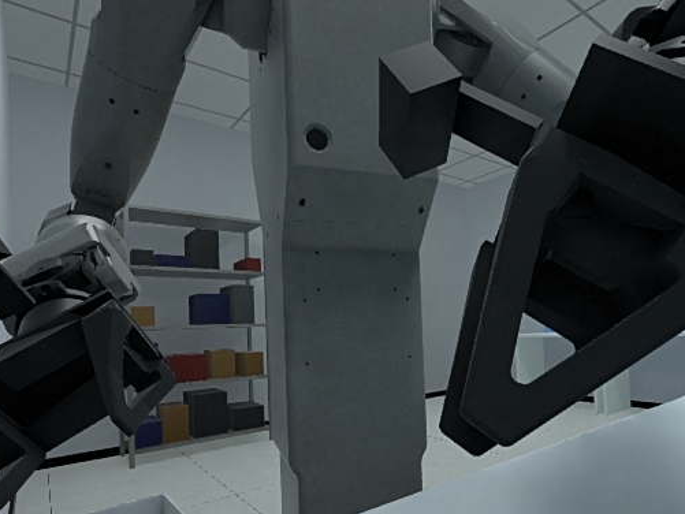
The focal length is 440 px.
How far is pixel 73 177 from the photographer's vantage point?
739mm

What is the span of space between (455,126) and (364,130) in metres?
0.339

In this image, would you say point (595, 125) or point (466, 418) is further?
point (595, 125)

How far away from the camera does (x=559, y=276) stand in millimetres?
155

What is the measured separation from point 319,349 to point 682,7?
1.424 feet

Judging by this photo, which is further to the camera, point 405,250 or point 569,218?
point 405,250

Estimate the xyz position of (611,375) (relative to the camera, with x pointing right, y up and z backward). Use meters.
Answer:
(0.068, -0.030, -0.100)

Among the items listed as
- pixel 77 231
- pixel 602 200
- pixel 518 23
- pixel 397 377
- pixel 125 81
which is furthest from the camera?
pixel 518 23

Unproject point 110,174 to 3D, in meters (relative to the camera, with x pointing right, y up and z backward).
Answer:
(-0.355, 0.119, -0.743)

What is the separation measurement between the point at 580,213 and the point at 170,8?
2.080 feet

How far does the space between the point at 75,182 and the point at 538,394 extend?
0.802 metres

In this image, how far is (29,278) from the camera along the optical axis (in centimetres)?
35.9

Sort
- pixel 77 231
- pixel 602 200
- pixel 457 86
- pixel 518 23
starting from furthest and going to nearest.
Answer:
pixel 518 23 → pixel 77 231 → pixel 457 86 → pixel 602 200

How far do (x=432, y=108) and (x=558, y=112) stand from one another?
54.4cm

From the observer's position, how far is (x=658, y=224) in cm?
11.1

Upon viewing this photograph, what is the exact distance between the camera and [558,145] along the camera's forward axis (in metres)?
0.126

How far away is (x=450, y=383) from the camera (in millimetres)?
132

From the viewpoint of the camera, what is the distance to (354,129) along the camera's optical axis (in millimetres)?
518

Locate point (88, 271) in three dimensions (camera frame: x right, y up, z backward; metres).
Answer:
(-0.207, -0.017, -0.385)

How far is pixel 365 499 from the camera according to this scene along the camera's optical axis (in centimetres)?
50.4

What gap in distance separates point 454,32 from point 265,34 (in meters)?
0.288

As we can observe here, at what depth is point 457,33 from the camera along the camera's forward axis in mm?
713

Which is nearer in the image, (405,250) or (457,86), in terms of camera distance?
(457,86)
